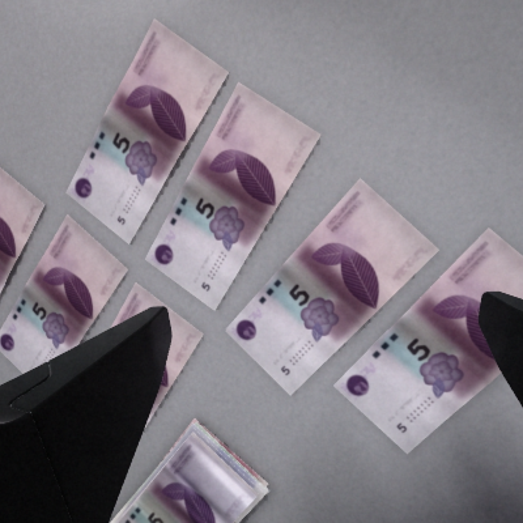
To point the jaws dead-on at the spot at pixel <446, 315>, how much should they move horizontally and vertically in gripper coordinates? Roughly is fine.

You'd move 8 cm right and 6 cm down.

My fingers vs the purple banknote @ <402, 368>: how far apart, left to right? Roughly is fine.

I'd say 6 cm right.

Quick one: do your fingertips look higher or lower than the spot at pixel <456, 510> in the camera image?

The fingertips are higher in the camera image.

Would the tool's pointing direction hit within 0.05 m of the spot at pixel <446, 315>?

no

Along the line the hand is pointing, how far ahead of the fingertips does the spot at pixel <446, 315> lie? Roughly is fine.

11 cm.

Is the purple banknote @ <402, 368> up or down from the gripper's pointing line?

Go down.

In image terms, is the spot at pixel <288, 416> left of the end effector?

yes

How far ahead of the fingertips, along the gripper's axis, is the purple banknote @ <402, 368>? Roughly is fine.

Close to 10 cm.

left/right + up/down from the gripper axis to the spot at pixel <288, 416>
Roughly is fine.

It's 1 cm left and 15 cm down.

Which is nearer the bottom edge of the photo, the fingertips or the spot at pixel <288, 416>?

The spot at pixel <288, 416> is closer to the bottom edge than the fingertips.

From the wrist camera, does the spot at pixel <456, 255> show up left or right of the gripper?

For the spot at pixel <456, 255>, it's right.

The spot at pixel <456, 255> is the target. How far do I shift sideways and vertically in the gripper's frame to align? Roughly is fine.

Move 9 cm right and 3 cm down.

